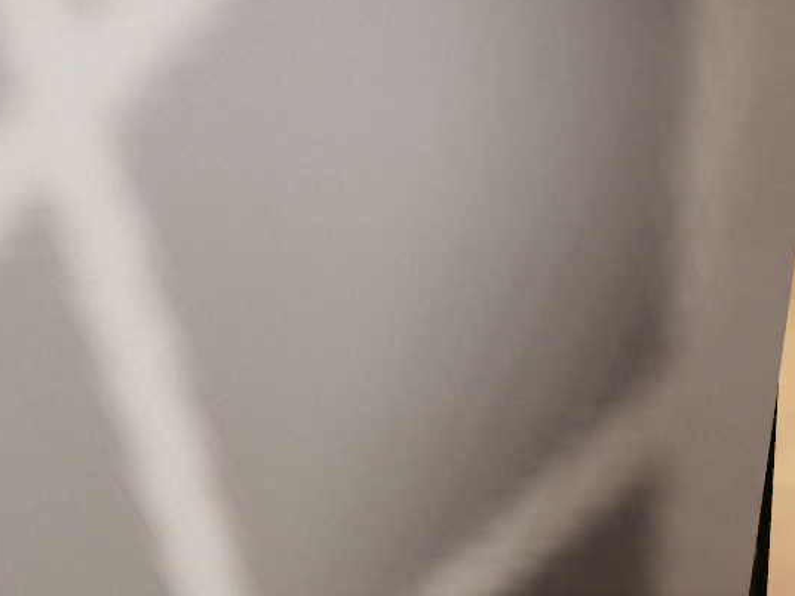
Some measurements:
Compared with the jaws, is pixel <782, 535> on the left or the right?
right

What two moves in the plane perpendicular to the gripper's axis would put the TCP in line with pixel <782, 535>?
right by 0.090 meters, down by 0.129 meters

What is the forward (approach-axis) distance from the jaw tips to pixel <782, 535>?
roughly 0.141 meters

